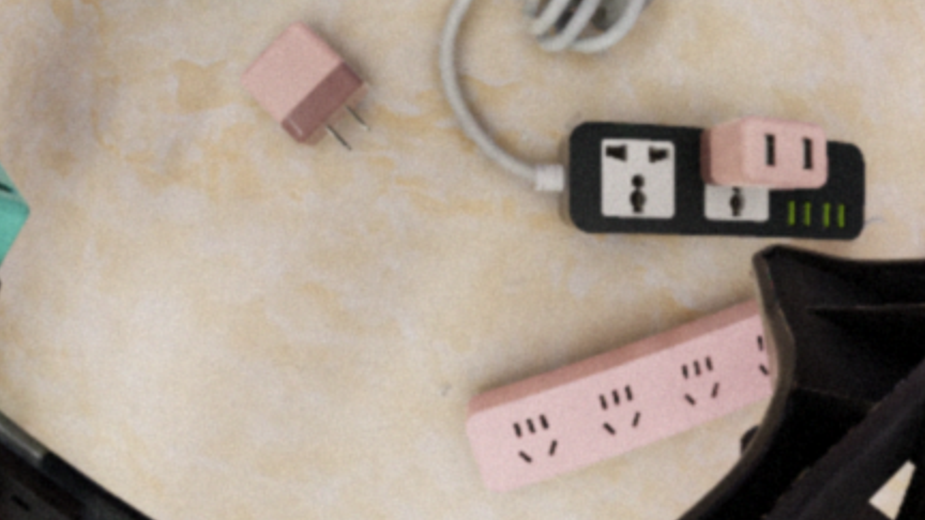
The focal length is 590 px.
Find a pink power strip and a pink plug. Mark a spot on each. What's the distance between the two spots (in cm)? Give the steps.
Pink power strip: at (699, 386), depth ≈ 26.2 cm
Pink plug: at (315, 101), depth ≈ 25.1 cm
Difference in the image plane ≈ 22.1 cm
Depth difference = 26.2 − 25.1 = 1.1 cm
Straight-line distance = √(difference in the image plane² + depth difference²) = √(22.1² + 1.1²) = 22.1 cm
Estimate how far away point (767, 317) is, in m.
0.12
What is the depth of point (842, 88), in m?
0.26
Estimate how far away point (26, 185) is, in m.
0.29
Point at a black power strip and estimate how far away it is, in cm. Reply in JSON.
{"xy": [609, 197], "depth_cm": 24.8}
